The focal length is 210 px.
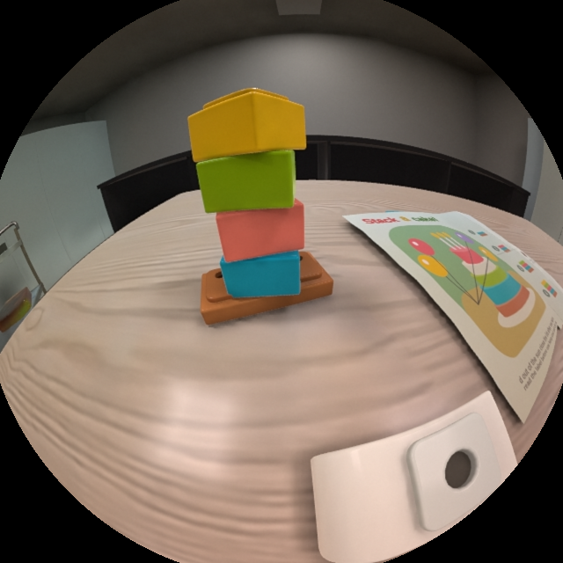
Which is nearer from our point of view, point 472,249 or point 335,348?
point 335,348

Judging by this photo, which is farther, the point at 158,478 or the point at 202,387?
the point at 202,387

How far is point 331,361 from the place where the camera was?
2.86 inches

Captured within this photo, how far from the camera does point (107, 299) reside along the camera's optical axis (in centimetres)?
11.1

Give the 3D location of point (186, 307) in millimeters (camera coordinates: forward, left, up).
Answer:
(102, 51, -14)

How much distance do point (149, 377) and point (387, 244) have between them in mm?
159

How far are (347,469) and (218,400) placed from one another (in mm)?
48

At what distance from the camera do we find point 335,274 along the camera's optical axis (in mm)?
117

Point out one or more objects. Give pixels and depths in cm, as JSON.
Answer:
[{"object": "brown base plate", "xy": [224, 303], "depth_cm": 8.8}, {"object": "yellow brick", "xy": [252, 120], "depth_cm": 4.4}, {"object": "blue brick", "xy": [254, 283], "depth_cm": 8.5}, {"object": "pink brick", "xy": [237, 242], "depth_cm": 7.3}, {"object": "green brick", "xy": [254, 171], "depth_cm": 5.8}, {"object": "instruction booklet", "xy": [488, 279], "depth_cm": 9.2}]

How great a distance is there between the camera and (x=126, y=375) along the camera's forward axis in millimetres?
67

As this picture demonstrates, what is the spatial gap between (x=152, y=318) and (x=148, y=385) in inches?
1.66

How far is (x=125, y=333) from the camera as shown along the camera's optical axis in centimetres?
8.6

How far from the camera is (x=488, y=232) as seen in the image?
15.6 cm

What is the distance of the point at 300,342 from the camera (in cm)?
8.1

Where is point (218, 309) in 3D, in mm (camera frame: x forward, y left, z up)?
(86, 27, -12)

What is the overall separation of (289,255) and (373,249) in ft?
0.29

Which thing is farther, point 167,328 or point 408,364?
point 167,328

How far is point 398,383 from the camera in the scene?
0.06 meters
